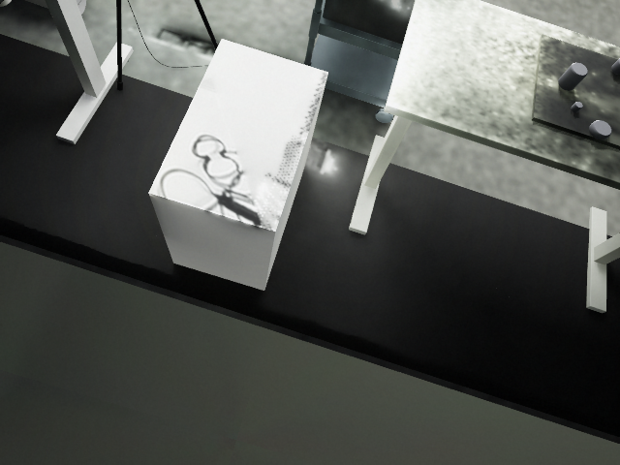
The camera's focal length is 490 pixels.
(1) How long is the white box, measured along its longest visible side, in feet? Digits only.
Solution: 2.5
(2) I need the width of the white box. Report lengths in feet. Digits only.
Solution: 1.3
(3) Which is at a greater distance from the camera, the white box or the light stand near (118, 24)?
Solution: light stand
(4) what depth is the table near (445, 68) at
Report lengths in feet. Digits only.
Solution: 4.4
